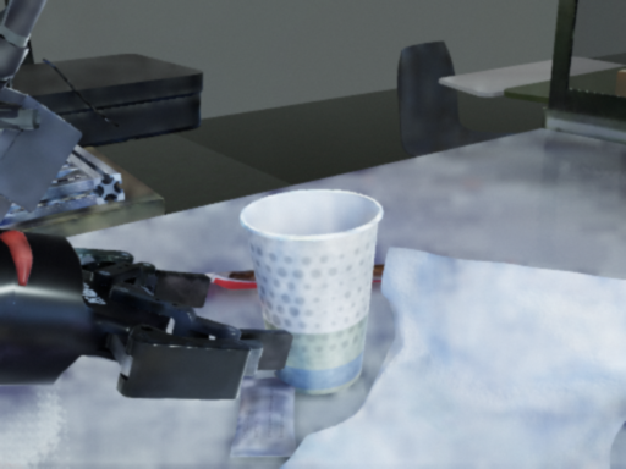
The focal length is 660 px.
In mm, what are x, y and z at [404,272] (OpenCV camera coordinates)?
(60, 25, 434)

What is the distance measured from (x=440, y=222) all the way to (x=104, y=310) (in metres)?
0.456

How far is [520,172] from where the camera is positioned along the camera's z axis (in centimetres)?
86.1

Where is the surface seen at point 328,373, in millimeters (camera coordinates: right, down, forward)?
(10, 87, 416)

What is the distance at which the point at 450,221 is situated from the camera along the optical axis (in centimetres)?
70.4

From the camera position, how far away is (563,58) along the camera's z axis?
106.9 cm

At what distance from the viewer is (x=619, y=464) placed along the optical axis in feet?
1.164

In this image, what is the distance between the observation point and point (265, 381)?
17.01 inches

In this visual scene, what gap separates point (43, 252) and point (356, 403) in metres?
0.212

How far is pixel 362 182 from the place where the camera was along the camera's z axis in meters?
0.847

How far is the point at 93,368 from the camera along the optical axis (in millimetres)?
463

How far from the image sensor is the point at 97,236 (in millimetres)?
703

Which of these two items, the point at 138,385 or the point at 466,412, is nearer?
the point at 138,385

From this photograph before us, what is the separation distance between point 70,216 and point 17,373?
61.6 cm

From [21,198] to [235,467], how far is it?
0.195 metres

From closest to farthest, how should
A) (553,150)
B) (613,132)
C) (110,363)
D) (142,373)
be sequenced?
(142,373)
(110,363)
(553,150)
(613,132)

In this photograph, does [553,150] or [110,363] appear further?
[553,150]

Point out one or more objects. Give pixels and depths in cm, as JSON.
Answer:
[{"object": "small flat packet", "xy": [252, 437], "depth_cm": 37.8}, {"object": "paper cup", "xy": [325, 229], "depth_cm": 45.2}]
